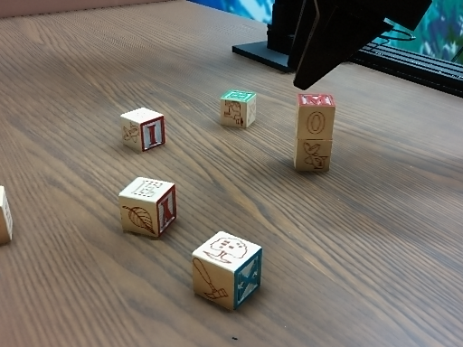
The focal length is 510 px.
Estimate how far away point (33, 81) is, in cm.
68.3
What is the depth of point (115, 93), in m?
0.638
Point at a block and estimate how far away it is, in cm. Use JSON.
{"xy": [155, 207], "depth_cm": 34.7}
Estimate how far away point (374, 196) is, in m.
0.410
